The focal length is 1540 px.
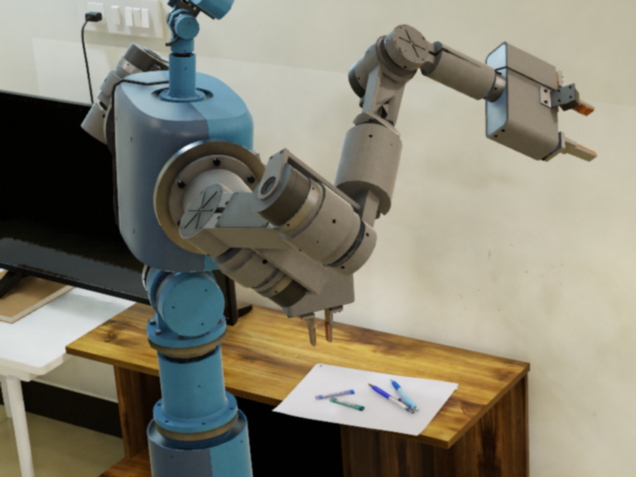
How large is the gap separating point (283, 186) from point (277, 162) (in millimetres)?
48

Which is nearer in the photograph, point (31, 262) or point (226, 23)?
point (226, 23)

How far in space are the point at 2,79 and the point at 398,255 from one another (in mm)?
1074

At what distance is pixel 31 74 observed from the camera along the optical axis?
3.508 m

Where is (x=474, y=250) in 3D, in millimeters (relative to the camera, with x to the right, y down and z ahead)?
(307, 23, 3017)

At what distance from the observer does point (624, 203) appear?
2801mm

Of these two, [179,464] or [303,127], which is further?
[303,127]

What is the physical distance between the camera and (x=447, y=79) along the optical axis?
6.370ft

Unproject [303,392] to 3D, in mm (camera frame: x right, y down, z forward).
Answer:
(-28, 296, 2978)

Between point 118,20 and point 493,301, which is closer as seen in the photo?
point 493,301

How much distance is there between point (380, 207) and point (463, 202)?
1.195 meters

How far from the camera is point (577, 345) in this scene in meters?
2.965

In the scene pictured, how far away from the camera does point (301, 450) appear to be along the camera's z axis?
2.994 meters

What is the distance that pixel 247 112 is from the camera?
2.216 metres

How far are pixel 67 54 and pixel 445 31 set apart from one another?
3.161 ft

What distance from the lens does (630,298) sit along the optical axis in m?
2.864

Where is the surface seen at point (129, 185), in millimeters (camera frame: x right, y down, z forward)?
(-277, -77, 2272)

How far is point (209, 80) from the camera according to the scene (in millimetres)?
2370

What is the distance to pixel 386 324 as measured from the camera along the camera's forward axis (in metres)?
3.204

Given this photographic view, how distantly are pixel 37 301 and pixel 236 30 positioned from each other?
2.624ft

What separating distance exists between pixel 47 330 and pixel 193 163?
4.419 ft

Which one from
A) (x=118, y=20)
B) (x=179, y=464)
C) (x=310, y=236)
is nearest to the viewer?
(x=310, y=236)

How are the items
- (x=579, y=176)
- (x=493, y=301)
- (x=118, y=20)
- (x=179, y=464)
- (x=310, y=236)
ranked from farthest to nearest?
(x=118, y=20), (x=493, y=301), (x=579, y=176), (x=179, y=464), (x=310, y=236)
